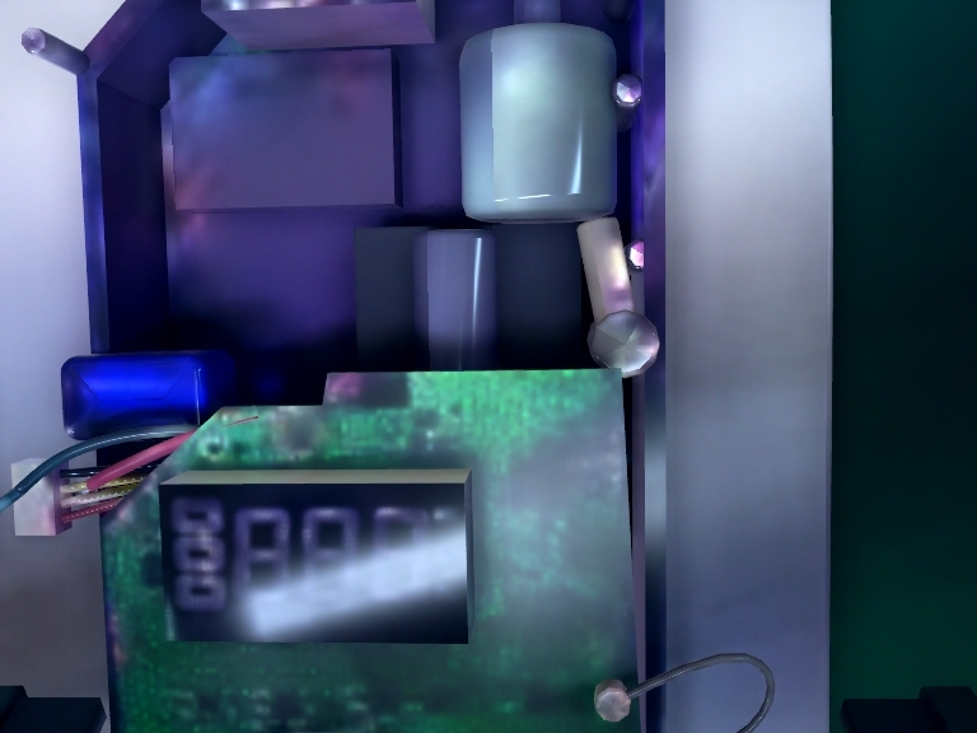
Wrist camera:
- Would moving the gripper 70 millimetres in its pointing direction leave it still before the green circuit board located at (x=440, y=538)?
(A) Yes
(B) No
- B
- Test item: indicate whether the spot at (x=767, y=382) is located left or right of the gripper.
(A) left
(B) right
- B
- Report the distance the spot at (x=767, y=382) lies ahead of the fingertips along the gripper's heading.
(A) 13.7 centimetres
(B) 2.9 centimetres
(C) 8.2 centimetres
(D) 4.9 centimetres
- C
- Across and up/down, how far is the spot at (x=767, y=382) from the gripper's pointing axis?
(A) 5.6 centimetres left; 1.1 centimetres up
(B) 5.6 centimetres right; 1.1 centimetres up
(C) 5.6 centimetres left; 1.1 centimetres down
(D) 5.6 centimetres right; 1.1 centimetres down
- D
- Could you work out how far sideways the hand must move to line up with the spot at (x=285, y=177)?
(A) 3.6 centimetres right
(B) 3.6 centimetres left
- B
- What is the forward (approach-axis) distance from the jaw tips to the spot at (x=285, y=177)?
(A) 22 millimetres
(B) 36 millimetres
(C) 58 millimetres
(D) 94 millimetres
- D
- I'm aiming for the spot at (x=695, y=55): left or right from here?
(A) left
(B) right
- B
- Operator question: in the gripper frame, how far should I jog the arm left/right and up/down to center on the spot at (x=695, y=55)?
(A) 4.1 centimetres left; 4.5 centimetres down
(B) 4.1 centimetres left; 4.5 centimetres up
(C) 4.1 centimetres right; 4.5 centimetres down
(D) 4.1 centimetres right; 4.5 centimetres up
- D
